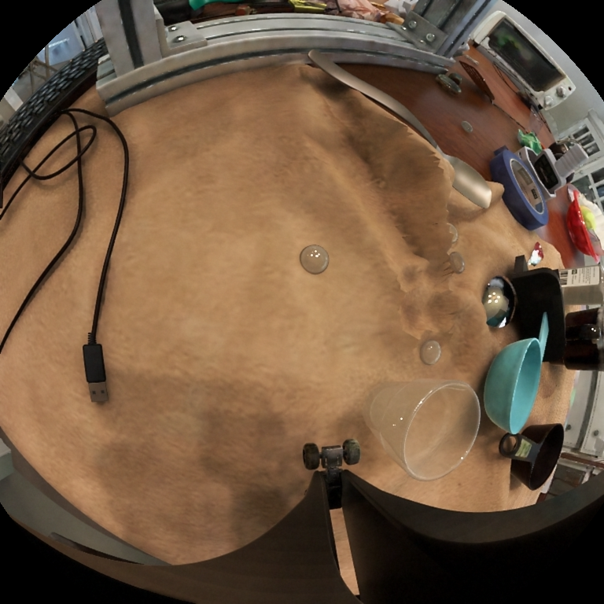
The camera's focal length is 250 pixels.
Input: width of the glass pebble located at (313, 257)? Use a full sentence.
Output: To grasp the glass pebble located at (313, 257), the gripper must open about 1.7 cm.
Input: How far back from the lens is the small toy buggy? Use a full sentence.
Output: The distance between the camera and the small toy buggy comes out to 8.7 cm.
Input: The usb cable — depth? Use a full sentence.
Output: The distance between the camera and the usb cable comes out to 11.2 cm.
